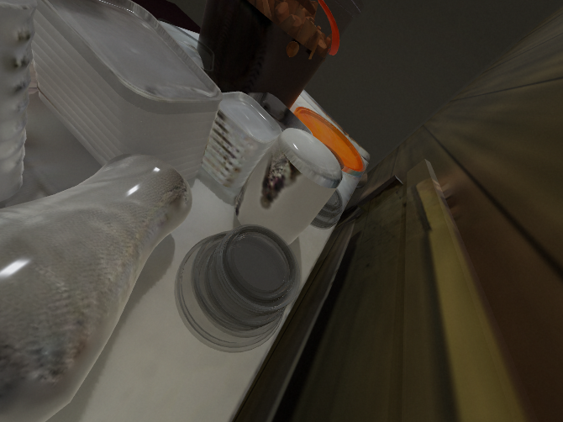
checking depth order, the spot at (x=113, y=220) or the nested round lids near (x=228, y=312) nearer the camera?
the spot at (x=113, y=220)
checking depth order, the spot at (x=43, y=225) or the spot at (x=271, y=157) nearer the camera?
the spot at (x=43, y=225)
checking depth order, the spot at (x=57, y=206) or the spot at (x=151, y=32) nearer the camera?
the spot at (x=57, y=206)
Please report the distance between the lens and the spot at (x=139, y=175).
11 centimetres
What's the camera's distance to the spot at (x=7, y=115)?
9 centimetres
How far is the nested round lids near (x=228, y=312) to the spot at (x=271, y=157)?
11 centimetres
